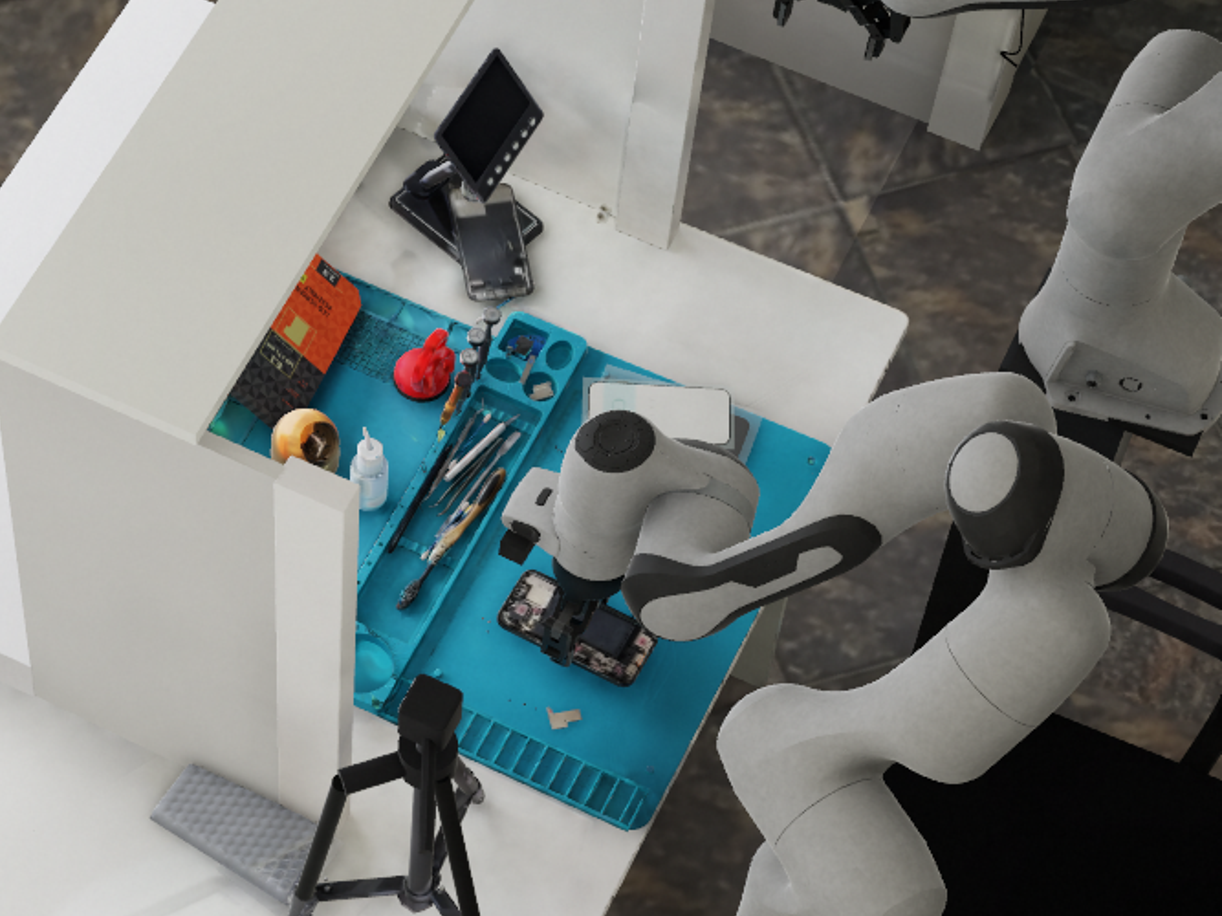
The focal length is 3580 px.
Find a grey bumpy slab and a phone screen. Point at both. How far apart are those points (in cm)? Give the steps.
Grey bumpy slab: at (261, 865), depth ~ 335.8 cm
Phone screen: at (502, 239), depth ~ 374.0 cm
Difference in the image plane ~ 66.3 cm
Depth difference = 374.0 - 335.8 = 38.2 cm
Distance = sqrt(difference in the image plane**2 + depth difference**2) = sqrt(66.3**2 + 38.2**2) = 76.5 cm
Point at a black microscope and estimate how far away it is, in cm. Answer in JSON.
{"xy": [501, 109], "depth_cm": 361.0}
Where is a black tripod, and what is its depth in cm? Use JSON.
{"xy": [436, 741], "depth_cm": 299.7}
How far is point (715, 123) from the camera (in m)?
4.84
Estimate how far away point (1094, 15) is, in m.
4.93
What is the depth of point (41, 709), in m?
3.46
